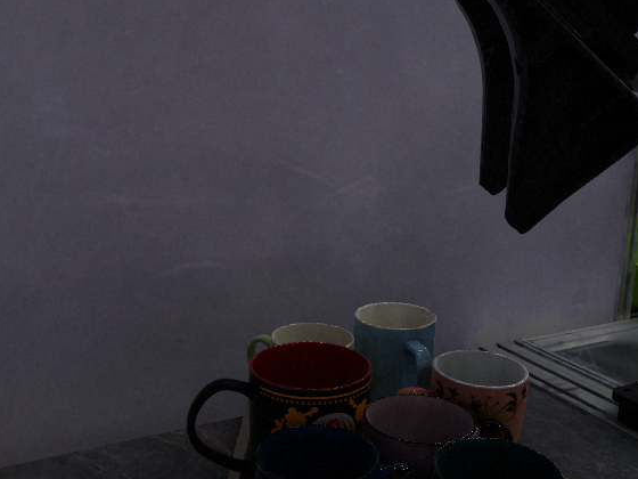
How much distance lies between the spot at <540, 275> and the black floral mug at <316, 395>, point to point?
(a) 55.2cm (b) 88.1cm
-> a
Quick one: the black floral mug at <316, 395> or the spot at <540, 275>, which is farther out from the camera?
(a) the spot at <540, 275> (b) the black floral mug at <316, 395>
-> a
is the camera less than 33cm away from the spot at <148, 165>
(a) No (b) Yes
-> a
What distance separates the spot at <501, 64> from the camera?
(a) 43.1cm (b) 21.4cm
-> a
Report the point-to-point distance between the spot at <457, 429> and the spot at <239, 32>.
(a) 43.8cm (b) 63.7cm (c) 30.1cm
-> a
